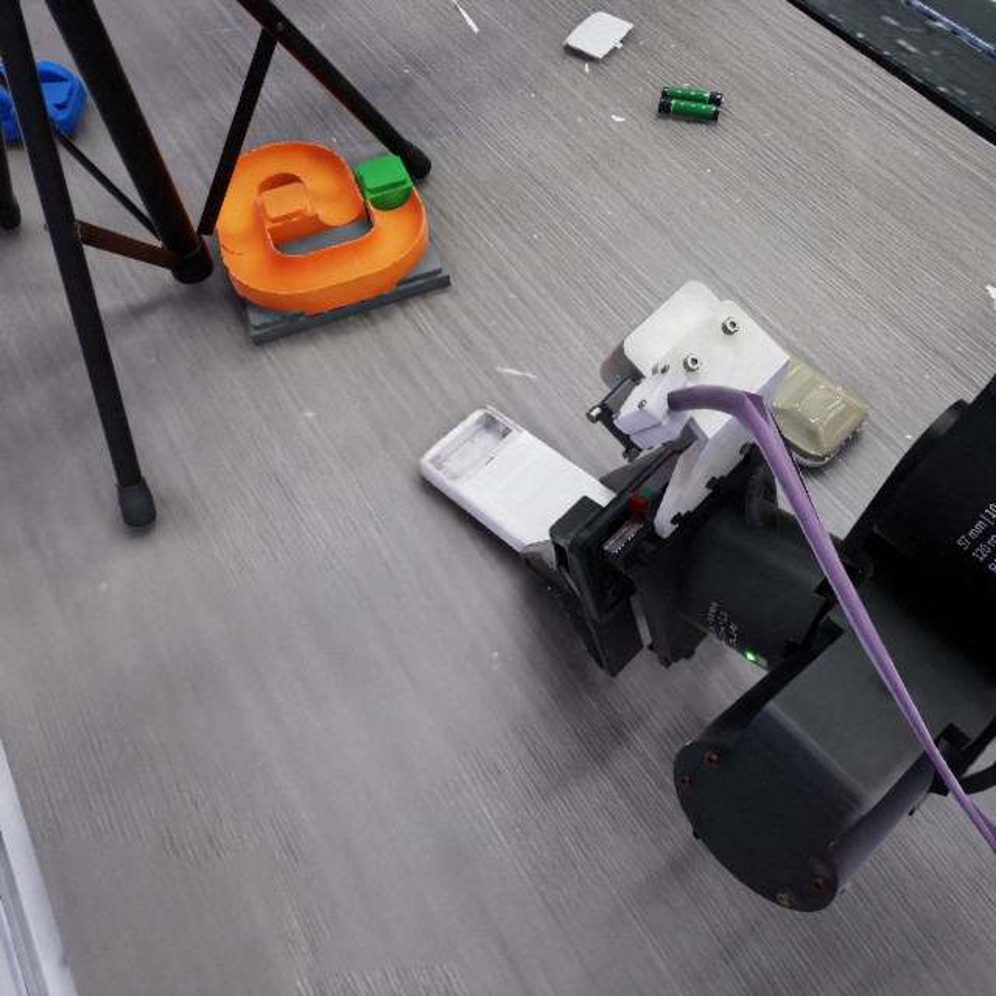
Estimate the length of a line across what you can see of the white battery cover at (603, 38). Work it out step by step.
Physical size: about 3.8 cm
Edges: (577, 28), (622, 46)
Size in pixels = sqrt((622 - 577)^2 + (46 - 28)^2) = 48 px
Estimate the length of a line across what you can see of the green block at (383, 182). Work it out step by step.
Physical size: about 3.3 cm
Edges: (374, 160), (395, 208)
Size in pixels = sqrt((395 - 374)^2 + (208 - 160)^2) = 52 px
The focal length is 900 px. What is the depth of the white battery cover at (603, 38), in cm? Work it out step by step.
Distance from the camera = focal length * physical size / size in pixels = 900 * 3.8 / 48 = 71.2 cm
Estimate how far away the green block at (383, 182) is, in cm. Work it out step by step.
Distance from the camera = focal length * physical size / size in pixels = 900 * 3.3 / 52 = 57.1 cm
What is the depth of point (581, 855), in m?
0.39
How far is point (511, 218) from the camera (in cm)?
60.0
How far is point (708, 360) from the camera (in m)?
0.29
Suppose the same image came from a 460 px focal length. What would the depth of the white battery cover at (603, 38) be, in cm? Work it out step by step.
Distance from the camera = focal length * physical size / size in pixels = 460 * 3.8 / 48 = 36.4 cm
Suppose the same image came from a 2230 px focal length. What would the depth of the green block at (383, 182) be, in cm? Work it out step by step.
Distance from the camera = focal length * physical size / size in pixels = 2230 * 3.3 / 52 = 141.5 cm
